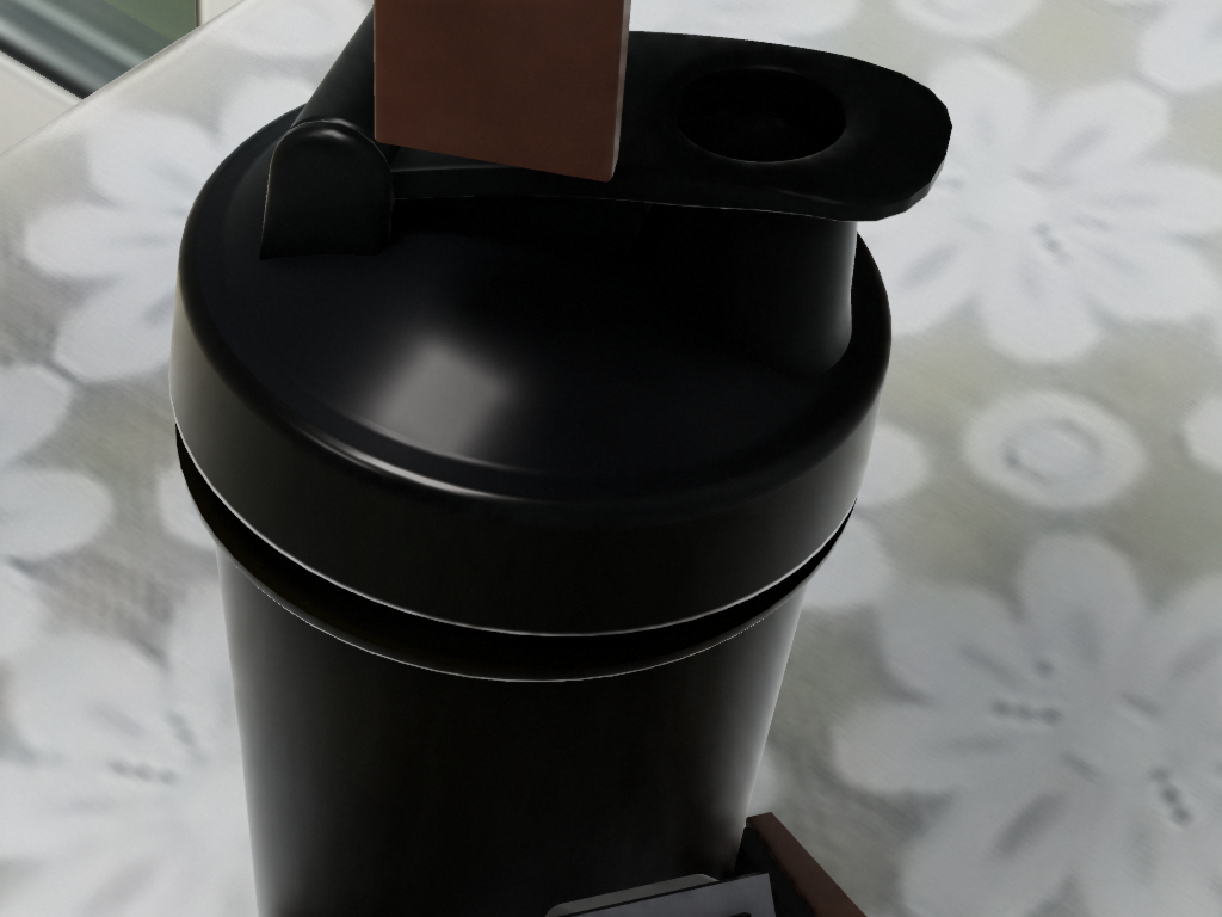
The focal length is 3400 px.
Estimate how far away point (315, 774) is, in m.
0.446
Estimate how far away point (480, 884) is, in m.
0.449
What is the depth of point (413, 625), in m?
0.414
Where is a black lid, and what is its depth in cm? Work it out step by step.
Pixel: (452, 448)
Edges: (176, 280), (887, 369)
Size in the image = √((887 − 176)² + (369 − 280)²) = 717 px
Actual size ≈ 8.8 cm
Distance = focal length × actual size / size in the image = 3400 × 8.8 / 717 = 41.7 cm
